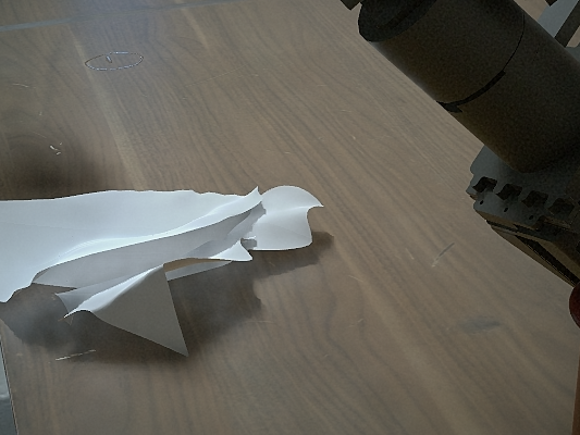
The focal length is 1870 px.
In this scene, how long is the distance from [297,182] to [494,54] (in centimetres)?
48.8

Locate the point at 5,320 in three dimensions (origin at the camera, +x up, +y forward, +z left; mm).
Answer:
(-61, 1109, 169)

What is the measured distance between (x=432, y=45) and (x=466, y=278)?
0.336m

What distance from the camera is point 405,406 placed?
0.970 meters

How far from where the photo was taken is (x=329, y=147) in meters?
1.351

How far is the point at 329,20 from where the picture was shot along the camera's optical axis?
166.4 cm

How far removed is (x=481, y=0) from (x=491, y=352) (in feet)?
0.903

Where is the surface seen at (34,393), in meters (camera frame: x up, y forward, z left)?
(-0.096, 1.016, 0.139)

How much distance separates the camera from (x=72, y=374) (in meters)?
1.034

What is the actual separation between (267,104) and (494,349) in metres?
0.475

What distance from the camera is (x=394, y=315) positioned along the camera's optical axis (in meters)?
1.075

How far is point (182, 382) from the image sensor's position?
1.015 metres

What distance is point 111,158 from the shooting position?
136.3 centimetres

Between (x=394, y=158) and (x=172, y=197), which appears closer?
(x=172, y=197)

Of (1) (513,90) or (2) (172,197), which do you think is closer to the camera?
(1) (513,90)

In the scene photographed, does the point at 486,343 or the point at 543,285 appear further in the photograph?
the point at 543,285

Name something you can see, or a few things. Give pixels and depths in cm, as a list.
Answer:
- white napkin (102, 235): 117.9 cm

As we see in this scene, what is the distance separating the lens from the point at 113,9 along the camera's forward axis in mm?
1753
